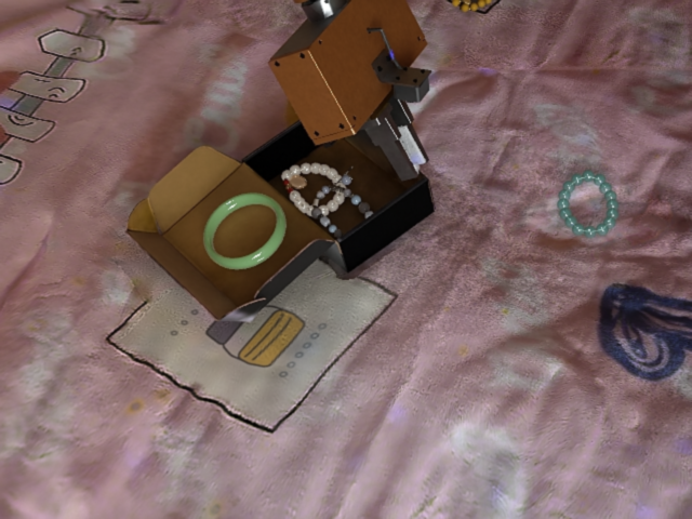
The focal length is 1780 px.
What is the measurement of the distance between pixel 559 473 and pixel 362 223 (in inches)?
11.68

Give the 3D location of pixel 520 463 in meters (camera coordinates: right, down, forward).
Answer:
(0.137, 0.160, 1.401)

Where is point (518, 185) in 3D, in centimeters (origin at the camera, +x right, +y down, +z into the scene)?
(15.9, -6.8, 164.5)

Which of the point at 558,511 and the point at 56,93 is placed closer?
the point at 558,511

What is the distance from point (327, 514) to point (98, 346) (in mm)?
269

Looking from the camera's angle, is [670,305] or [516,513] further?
[670,305]

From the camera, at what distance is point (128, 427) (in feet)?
4.741

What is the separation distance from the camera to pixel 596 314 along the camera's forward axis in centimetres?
152.3

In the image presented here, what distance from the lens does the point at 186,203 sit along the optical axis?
1.619 metres

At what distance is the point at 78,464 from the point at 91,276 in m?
0.213

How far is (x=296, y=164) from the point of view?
5.484ft

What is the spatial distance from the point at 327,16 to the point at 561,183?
0.982 feet

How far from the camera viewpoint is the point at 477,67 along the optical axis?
69.28 inches

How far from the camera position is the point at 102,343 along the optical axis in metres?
1.517

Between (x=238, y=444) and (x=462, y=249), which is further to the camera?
(x=462, y=249)

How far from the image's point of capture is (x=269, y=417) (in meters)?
1.449

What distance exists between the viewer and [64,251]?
5.246 ft
